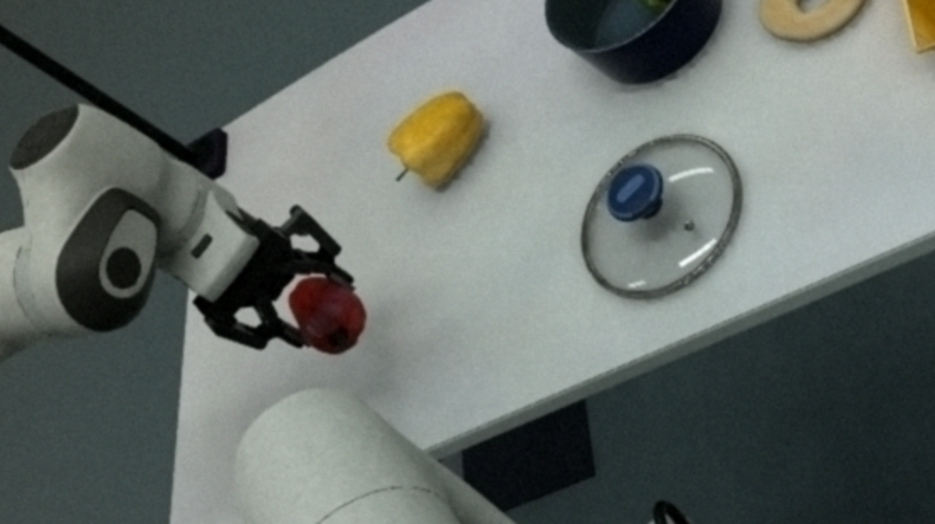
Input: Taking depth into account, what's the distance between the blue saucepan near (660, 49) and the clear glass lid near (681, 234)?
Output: 0.20 m
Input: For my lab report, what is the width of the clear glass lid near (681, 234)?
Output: 0.17 m
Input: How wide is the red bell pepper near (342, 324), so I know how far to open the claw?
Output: 0.08 m
